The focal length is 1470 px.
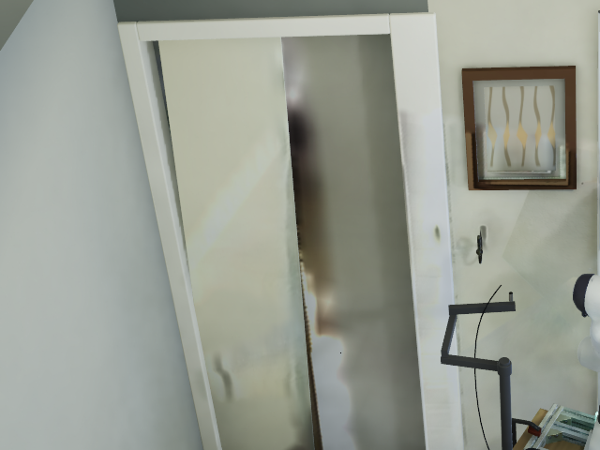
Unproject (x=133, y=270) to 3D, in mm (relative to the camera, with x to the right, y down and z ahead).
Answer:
(-520, 142, 4582)

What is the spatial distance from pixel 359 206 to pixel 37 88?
146.1 cm

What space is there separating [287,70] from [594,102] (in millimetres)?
970

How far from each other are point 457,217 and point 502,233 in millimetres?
152

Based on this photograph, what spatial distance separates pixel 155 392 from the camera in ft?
15.772

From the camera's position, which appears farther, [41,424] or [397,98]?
[397,98]

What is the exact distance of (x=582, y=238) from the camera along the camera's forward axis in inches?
182.38

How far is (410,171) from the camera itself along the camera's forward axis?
456.4 cm

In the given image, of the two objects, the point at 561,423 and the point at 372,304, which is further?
the point at 372,304

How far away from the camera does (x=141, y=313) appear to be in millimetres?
4658

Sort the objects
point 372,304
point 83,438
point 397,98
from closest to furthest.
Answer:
point 83,438, point 397,98, point 372,304

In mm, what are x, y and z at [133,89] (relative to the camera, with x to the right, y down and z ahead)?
(-516, -420, 4546)

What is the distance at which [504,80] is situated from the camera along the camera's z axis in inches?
170.75

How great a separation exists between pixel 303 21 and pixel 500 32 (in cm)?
57.6

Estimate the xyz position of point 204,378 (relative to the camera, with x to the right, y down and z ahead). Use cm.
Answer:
(-33.8, 54.4, 520.7)

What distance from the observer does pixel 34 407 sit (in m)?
3.746

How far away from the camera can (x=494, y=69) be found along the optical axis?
4.314 metres

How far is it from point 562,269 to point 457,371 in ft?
1.814

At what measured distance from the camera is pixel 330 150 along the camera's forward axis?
4.795m

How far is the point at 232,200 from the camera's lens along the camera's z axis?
15.677 ft

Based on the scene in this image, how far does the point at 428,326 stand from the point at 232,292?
676mm

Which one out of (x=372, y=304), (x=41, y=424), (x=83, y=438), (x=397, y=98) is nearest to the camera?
(x=41, y=424)

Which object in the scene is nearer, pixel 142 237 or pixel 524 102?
pixel 524 102
